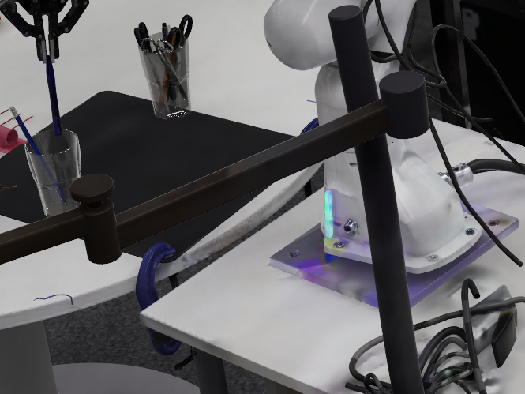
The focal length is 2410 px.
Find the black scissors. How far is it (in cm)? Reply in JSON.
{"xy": [179, 37], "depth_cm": 366.0}
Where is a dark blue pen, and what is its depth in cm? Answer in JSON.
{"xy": [53, 85], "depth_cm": 339.0}
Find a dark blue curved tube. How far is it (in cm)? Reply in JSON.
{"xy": [146, 282], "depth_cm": 331.9}
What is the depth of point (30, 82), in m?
3.913
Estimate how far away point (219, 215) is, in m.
3.446
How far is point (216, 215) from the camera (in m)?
3.445
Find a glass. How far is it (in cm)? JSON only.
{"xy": [167, 66], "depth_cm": 366.4}
